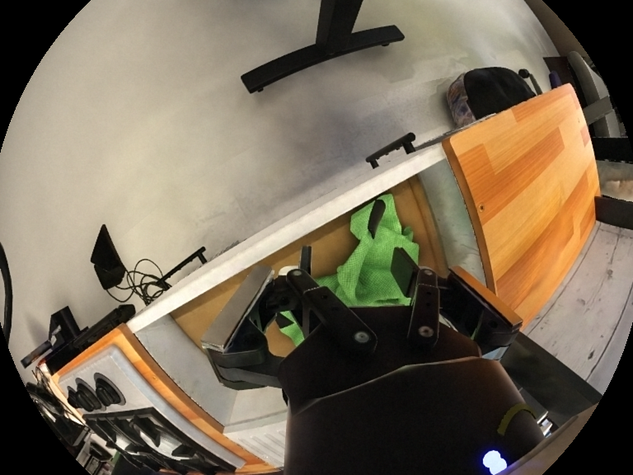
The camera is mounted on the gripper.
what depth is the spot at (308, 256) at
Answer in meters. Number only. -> 0.14
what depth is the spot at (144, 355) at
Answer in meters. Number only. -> 0.15
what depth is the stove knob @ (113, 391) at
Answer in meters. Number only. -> 0.13
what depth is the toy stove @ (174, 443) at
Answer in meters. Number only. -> 0.15
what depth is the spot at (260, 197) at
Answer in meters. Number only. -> 0.69
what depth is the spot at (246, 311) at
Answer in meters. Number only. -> 0.09
